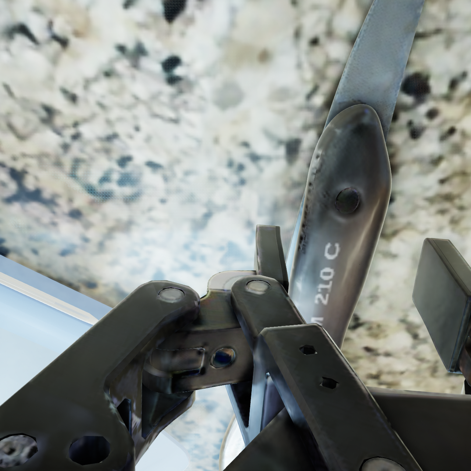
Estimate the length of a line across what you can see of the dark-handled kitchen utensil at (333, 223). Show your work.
True size ≈ 2.3 cm
Opposite edges: (301, 218), (380, 232)
Size in the image = √((380 − 301)² + (232 − 218)²) = 80 px
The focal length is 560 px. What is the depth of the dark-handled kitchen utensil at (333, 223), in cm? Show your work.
Depth = focal length × true size ÷ size in the image = 560 × 2.3 ÷ 80 = 16.1 cm
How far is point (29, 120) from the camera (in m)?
0.158
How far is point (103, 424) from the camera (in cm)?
8.0
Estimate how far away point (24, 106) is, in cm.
15.5
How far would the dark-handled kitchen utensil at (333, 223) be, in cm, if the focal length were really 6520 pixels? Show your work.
Depth = focal length × true size ÷ size in the image = 6520 × 2.3 ÷ 80 = 187.4 cm
